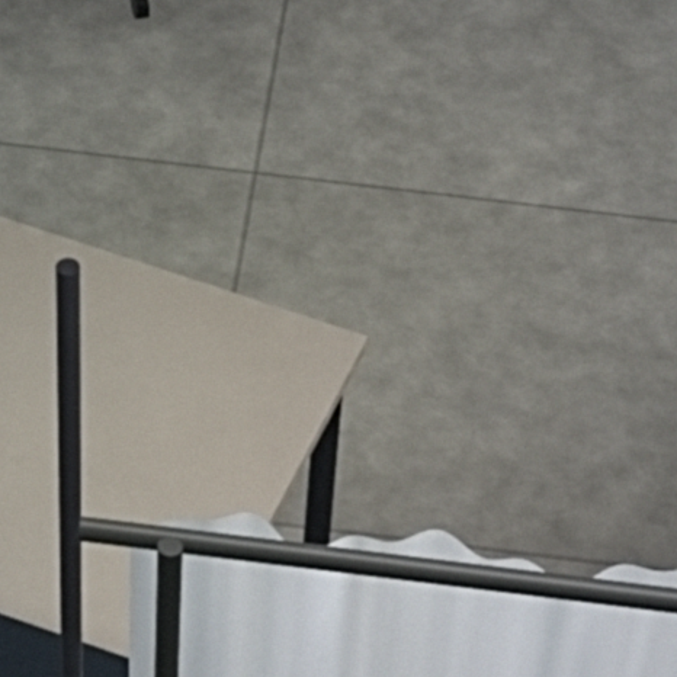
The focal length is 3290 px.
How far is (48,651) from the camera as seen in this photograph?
13.769 feet

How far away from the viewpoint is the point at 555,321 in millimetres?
5709

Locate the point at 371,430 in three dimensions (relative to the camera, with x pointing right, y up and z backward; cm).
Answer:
(5.5, -15.5, -551.6)

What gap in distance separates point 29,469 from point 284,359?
0.406 m

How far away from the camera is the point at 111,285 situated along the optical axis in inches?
184.19

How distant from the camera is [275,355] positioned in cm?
460.6

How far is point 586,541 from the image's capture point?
538.1 centimetres

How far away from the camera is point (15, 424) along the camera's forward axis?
14.738ft

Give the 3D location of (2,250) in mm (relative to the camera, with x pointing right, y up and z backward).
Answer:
(-481, 126, -4712)

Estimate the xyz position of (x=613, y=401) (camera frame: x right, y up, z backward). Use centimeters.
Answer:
(46.7, -10.7, -559.1)

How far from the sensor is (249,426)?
4514 millimetres

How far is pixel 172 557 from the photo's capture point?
279.7 centimetres

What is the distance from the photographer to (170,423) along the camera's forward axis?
451.0cm
